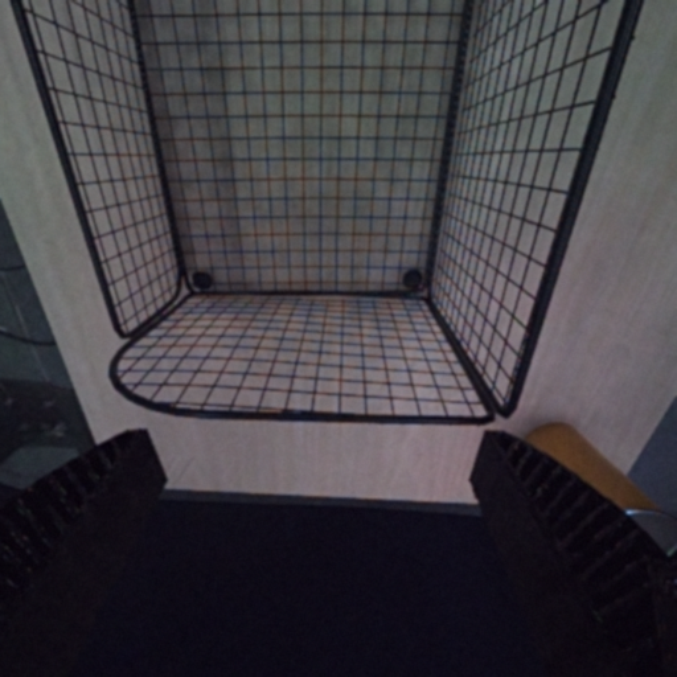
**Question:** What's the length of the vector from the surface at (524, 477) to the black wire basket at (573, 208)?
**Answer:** The distance is about 8.5 centimetres.

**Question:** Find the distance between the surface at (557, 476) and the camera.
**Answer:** The surface at (557, 476) sits about 9.5 centimetres away.

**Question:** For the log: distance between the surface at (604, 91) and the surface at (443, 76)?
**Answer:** About 15.8 centimetres.

